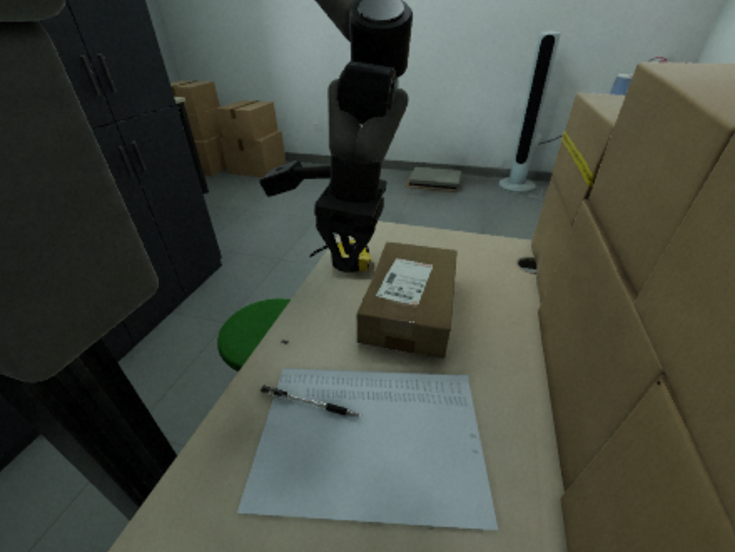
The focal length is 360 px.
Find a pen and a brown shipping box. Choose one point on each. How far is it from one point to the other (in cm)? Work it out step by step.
Pen: pixel (311, 402), depth ≈ 52.0 cm
Brown shipping box: pixel (385, 320), depth ≈ 57.9 cm
Gap in the image plane ≈ 15.9 cm
Depth gap = 57.9 − 52.0 = 5.9 cm
Straight-line distance = √(gap in the image plane² + depth gap²) = √(15.9² + 5.9²) = 17.0 cm
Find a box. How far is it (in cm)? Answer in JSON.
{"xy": [648, 547], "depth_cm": 25.9}
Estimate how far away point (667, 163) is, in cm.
33.7
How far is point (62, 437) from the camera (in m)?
0.525
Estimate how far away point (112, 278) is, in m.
0.380
